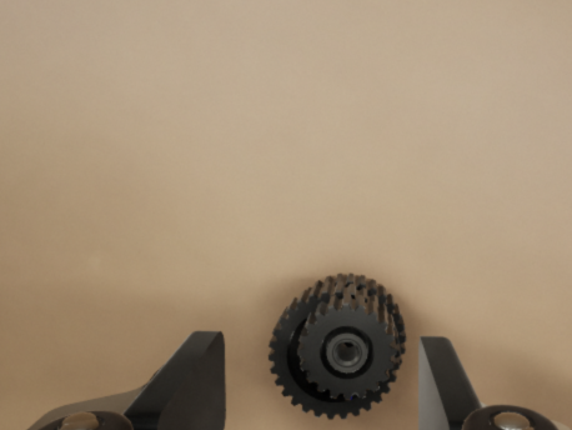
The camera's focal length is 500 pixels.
Moving straight along its axis, the tool tip reaches the level of the small black gear at 327,323 after 7 mm.
Looking down the gripper's axis, the fingertips are behind the spot at pixel 327,129 by 38 mm.
The lateral and vertical move bringing the gripper in line with the small black gear at 327,323 is 1 mm right and 10 mm up.
